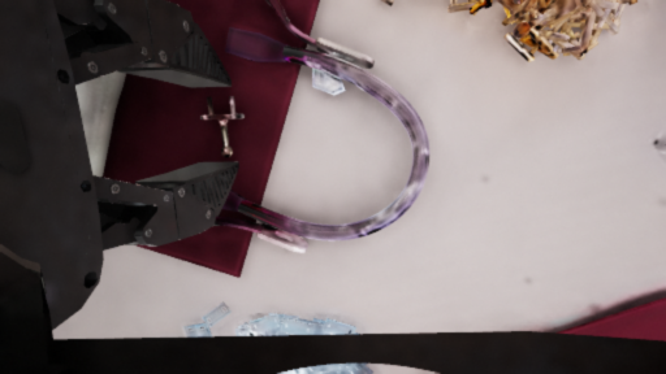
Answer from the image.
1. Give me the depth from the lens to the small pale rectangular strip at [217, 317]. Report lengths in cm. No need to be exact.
about 24 cm
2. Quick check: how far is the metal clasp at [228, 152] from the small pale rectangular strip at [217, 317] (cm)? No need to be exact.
about 13 cm
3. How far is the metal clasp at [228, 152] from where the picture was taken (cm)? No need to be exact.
about 20 cm
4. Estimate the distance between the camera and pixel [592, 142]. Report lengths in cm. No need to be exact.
about 20 cm
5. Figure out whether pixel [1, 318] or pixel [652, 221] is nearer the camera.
pixel [1, 318]
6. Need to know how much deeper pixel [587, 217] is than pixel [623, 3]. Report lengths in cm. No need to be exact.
about 3 cm
